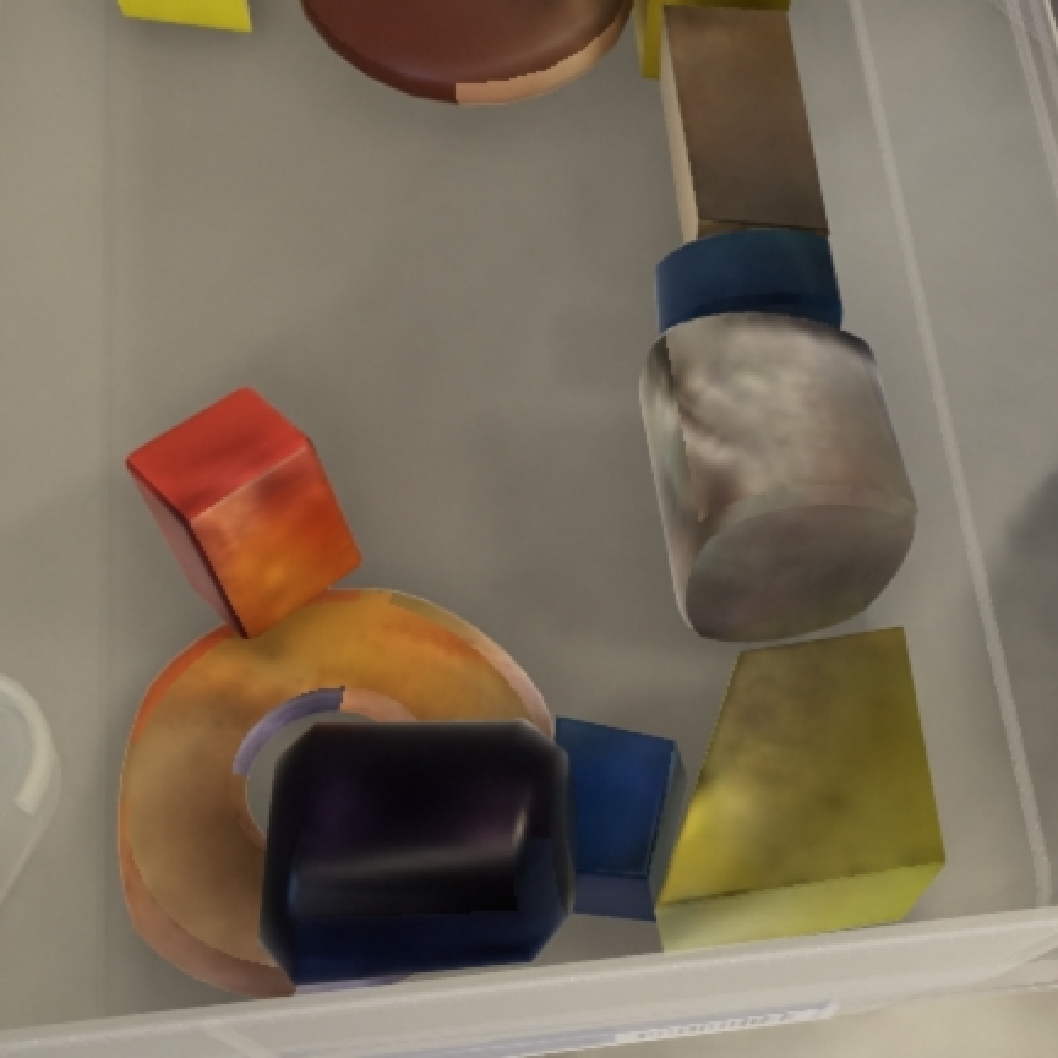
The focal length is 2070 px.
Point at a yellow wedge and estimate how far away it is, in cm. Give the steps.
Position in the image: (770, 792)
Edges: (688, 806), (927, 768)
Size in the image = sqrt((927 - 688)^2 + (806 - 768)^2) = 242 px
Physical size ≈ 4.2 cm
Distance from the camera = focal length * physical size / size in the image = 2070 * 4.2 / 242 = 35.9 cm
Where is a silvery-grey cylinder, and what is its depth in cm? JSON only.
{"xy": [819, 517], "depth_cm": 36.1}
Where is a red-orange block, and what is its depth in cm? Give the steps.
Position in the image: (251, 554)
Edges: (193, 416), (304, 604)
Size in the image = sqrt((304 - 193)^2 + (604 - 416)^2) = 218 px
Physical size ≈ 4.0 cm
Distance from the camera = focal length * physical size / size in the image = 2070 * 4.0 / 218 = 38.0 cm
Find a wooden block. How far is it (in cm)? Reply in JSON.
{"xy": [738, 131], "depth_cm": 42.3}
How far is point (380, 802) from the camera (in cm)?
31.2
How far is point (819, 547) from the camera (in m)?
0.37
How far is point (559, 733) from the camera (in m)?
0.36
